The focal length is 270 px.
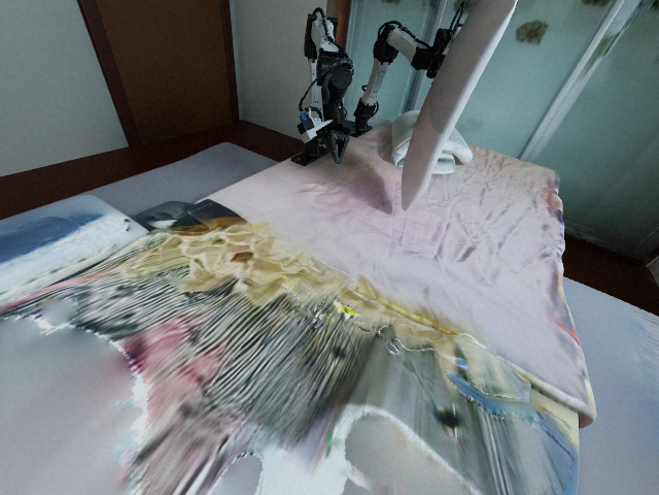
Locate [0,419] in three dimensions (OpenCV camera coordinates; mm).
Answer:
(-469, 245, 386)

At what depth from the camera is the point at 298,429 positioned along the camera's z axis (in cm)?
42.4

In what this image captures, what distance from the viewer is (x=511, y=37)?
1440mm

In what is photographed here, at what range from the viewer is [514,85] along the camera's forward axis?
5.003ft

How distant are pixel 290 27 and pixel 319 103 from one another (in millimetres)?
1484

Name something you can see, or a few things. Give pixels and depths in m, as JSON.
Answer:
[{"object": "crumpled patterned blanket", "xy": [307, 298], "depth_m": 0.590}, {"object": "pillow", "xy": [448, 107], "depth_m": 0.622}]

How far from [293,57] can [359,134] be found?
118.3 centimetres

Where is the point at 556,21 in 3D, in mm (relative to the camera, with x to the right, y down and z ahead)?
(1113, -1108, 1326)

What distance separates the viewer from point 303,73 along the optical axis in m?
2.10

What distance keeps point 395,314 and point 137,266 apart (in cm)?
58.4

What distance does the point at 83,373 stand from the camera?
0.44 meters

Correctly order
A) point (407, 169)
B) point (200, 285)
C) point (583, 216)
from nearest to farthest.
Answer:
point (200, 285) → point (407, 169) → point (583, 216)

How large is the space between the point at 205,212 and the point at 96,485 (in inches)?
22.77

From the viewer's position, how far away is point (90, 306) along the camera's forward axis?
51.4 cm

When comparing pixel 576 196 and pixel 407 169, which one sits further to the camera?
pixel 576 196

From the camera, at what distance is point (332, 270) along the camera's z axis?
0.67 meters

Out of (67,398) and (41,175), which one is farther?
(41,175)

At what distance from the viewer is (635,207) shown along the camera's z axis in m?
1.53
